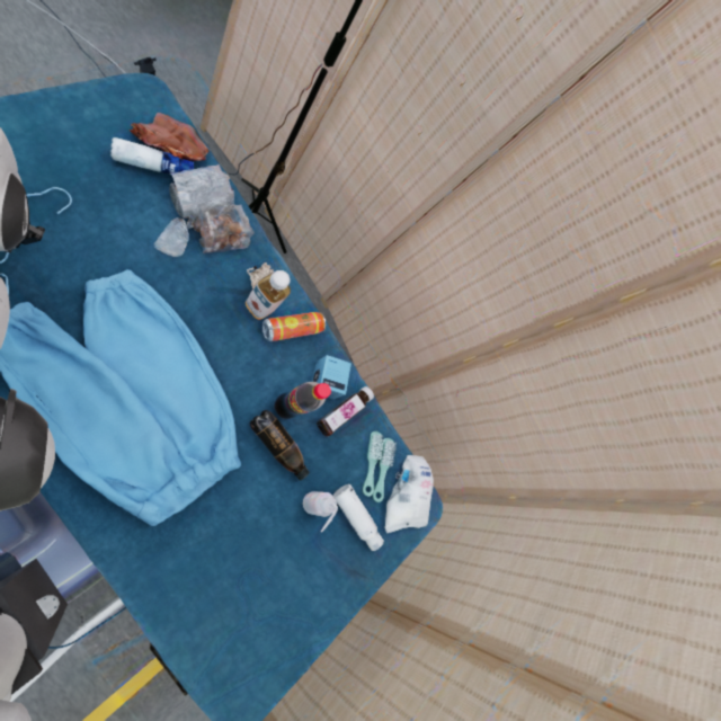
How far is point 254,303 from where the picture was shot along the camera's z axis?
1049mm

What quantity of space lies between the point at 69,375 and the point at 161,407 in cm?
17.9

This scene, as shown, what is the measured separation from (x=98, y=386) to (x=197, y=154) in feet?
2.003

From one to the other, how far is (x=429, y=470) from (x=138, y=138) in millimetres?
1105

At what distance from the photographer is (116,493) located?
827 millimetres

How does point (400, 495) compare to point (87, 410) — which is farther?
point (400, 495)

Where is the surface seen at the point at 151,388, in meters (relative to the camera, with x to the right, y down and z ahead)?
(-0.444, 0.059, 0.935)

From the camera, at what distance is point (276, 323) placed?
1061 millimetres

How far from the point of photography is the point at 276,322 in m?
1.063

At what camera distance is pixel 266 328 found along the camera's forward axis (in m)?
1.090

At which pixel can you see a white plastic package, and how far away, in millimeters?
(418, 493), 1114 millimeters

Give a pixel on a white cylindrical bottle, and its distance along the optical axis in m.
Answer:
[346,495], 1.047 m

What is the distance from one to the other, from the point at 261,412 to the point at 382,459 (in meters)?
0.348

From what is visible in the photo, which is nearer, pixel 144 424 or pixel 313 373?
pixel 144 424

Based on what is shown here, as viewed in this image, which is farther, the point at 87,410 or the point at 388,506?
the point at 388,506

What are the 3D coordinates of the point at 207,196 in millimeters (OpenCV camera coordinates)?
(-364, -391, 1050)

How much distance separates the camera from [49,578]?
3.574 ft

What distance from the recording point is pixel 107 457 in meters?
0.865

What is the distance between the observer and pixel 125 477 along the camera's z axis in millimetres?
868
